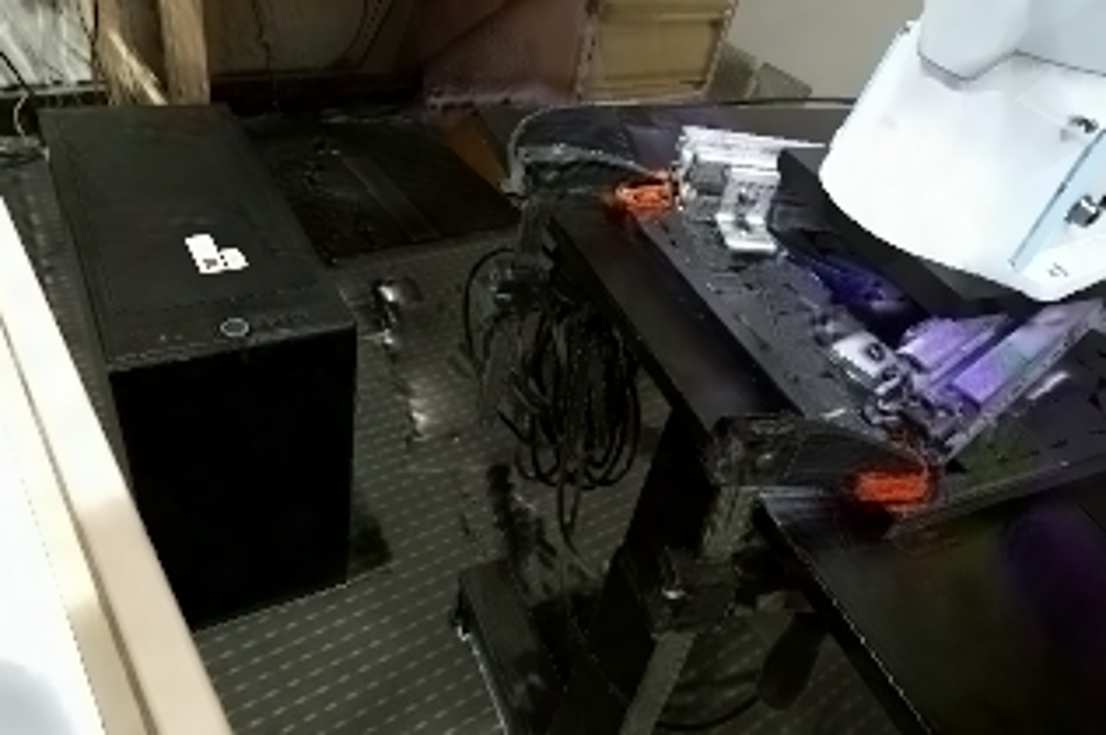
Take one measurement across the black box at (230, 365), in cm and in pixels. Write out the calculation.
Actual size: about 68.4 cm
Endpoints: (165, 105), (289, 601)
Apparent size = sqrt((289 - 165)^2 + (601 - 105)^2) = 511 px
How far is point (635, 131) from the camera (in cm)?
65.7
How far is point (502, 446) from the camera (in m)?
1.39
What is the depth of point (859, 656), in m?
0.32
